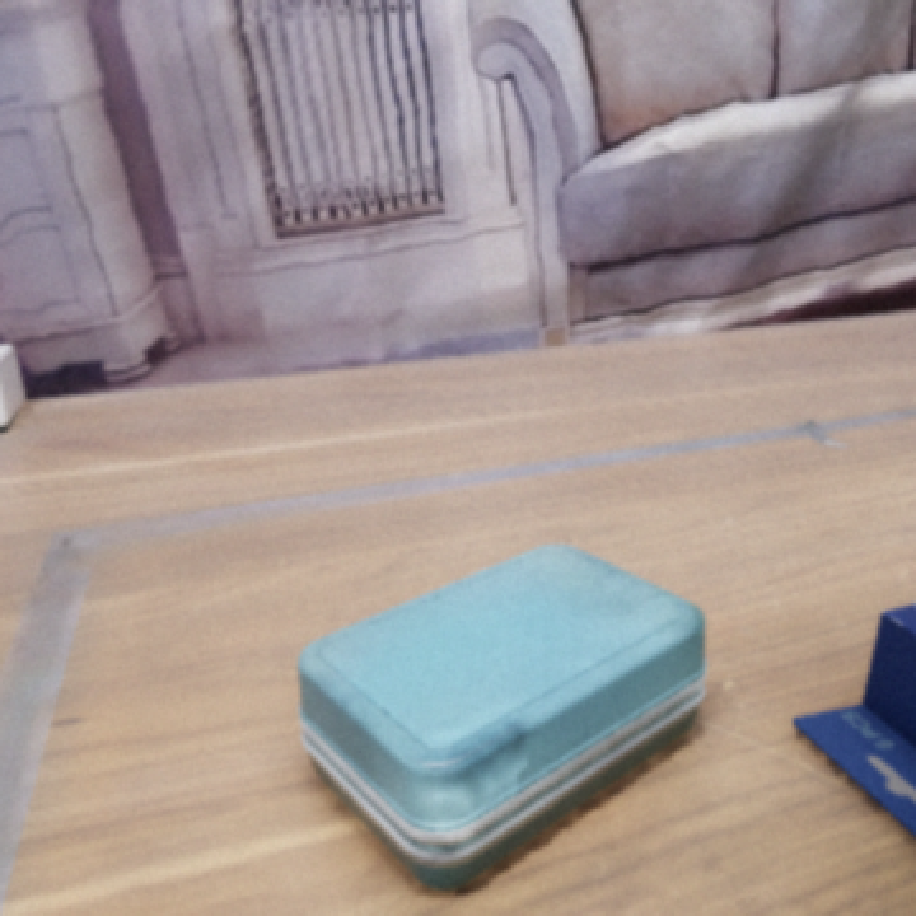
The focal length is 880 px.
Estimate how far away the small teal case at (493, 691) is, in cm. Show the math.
Physical span ≈ 12.2 cm
Opposite edges: (338, 798), (652, 582)
Span in pixels = sqrt((652 - 338)^2 + (798 - 582)^2) = 381 px
Depth = focal length * physical span / span in pixels = 880 * 12.2 / 381 = 28.2 cm
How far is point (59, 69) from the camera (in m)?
0.607
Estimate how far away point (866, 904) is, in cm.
23.3
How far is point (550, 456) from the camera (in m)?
0.545
